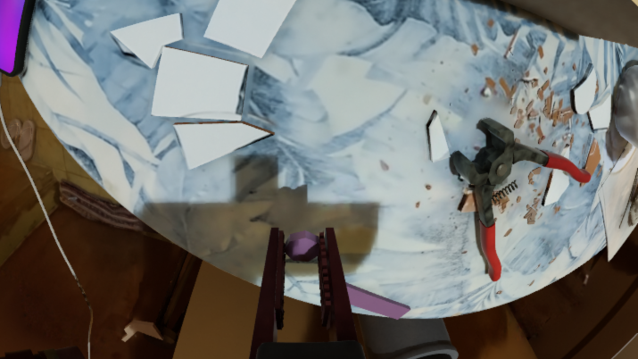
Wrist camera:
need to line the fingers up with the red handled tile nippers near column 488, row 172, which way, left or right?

Right.

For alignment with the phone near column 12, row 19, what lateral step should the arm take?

21.5 cm left.

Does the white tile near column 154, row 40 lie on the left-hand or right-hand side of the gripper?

Left.

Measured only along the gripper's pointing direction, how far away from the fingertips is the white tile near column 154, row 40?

6.3 cm.

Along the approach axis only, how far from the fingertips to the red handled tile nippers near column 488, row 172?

4.3 cm.

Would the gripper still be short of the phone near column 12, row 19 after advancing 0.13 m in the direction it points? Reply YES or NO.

NO.

